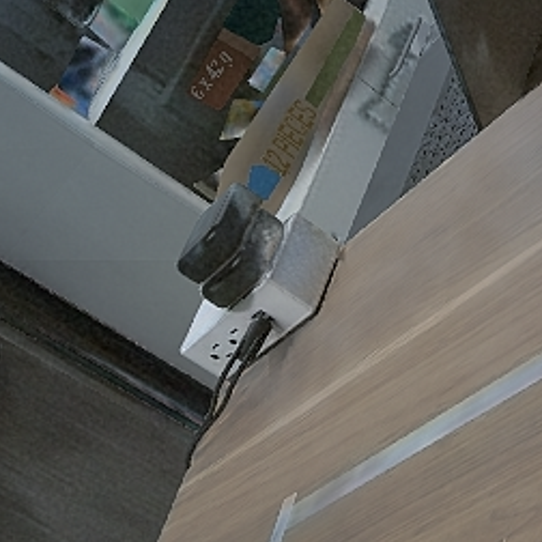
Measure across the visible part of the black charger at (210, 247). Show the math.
Actual span ~ 7.8 cm
Endpoints: (194, 281), (242, 185)
Span in the image = sqrt((242 - 194)**2 + (281 - 185)**2) = 107 px
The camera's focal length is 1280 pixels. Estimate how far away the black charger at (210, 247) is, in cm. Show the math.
Distance = focal length * actual span / span in the image = 1280 * 7.8 / 107 = 93.3 cm
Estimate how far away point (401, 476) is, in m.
0.667
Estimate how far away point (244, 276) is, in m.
0.912
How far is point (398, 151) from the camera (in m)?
1.177
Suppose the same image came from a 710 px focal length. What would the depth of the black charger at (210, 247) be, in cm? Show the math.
Distance = focal length * actual span / span in the image = 710 * 7.8 / 107 = 51.8 cm
